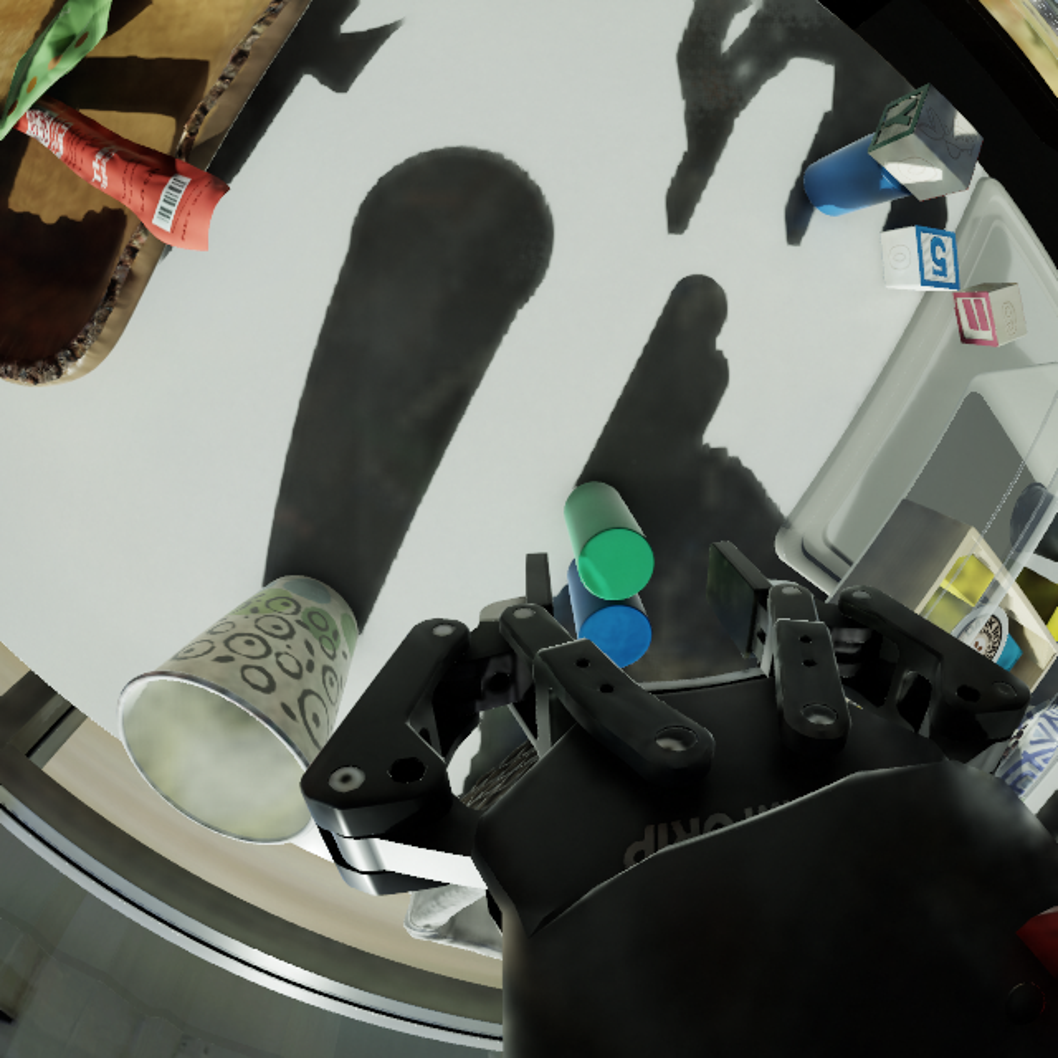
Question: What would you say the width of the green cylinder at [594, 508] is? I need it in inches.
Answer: I'd say 1.0 inches.

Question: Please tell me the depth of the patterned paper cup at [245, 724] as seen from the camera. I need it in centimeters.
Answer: Roughly 22.3 centimeters from the viewpoint.

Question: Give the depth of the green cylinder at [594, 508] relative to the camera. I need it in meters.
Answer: 0.209 meters, roughly.

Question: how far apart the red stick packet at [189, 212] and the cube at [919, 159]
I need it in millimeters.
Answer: Estimated: 265 millimeters.

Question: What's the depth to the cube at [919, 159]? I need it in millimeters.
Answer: Approximately 119 millimeters.

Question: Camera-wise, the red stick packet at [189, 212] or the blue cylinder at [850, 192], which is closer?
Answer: The red stick packet is nearer the lens.

